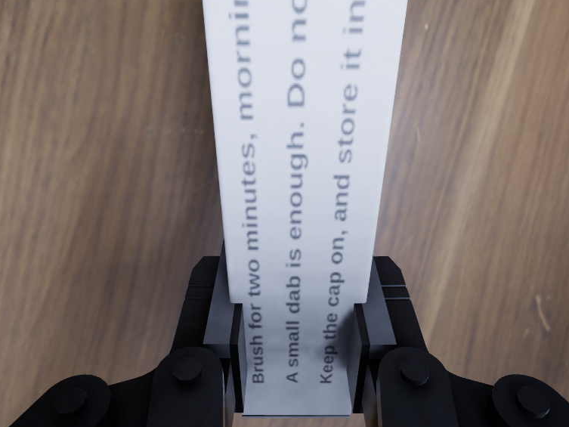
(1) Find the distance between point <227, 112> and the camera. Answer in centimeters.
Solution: Somewhere near 7.4 centimeters.
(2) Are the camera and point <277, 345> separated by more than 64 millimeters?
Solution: Yes.
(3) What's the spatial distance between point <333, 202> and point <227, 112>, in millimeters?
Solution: Looks like 25 millimeters.
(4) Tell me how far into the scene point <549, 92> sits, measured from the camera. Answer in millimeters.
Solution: Roughly 235 millimeters from the viewpoint.
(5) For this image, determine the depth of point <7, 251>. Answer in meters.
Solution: 0.229 meters, roughly.
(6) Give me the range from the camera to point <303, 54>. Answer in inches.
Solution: The depth is 2.7 inches.
